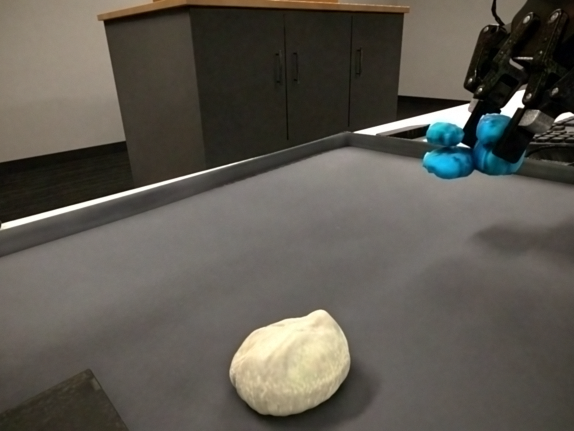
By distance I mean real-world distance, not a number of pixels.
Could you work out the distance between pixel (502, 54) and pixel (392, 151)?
~0.315 metres
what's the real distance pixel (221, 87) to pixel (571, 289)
~1.486 metres
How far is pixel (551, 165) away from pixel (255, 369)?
~0.477 metres
